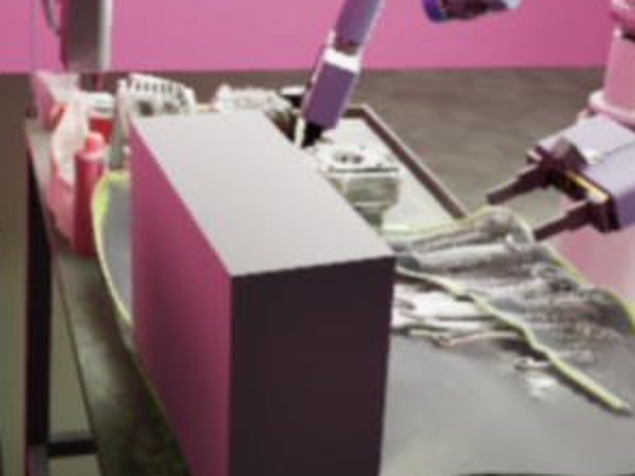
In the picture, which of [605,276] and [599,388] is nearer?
[599,388]

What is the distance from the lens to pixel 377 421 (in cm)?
84.8

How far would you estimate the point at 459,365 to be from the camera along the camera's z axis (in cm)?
110.7

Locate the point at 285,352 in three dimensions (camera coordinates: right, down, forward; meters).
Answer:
(-0.021, 0.075, 0.796)

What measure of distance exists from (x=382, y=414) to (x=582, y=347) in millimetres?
401

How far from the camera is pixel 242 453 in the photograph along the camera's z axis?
818 millimetres

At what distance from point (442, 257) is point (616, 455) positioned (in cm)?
39.2

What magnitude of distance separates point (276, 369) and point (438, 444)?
229 mm

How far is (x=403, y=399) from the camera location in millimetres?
1031

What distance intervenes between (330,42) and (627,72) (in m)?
0.443

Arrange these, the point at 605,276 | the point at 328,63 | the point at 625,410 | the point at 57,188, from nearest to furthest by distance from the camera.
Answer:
the point at 625,410 < the point at 57,188 < the point at 328,63 < the point at 605,276

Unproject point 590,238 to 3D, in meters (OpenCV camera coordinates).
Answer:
(0.406, 0.001, 1.765)

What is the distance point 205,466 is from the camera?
0.879 meters

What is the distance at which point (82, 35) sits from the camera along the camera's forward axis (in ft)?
4.262

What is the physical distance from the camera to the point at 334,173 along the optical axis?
137.8cm

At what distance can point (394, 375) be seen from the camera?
1067mm

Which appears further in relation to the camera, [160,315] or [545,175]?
[545,175]
